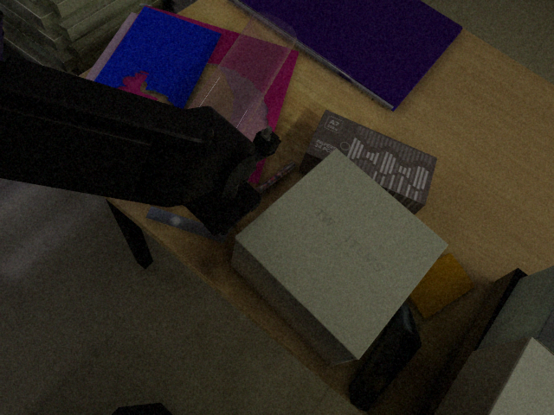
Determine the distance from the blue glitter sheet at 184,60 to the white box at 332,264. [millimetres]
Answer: 456 millimetres
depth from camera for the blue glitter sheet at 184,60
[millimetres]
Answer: 689 millimetres
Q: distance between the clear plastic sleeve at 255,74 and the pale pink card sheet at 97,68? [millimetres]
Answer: 265 millimetres
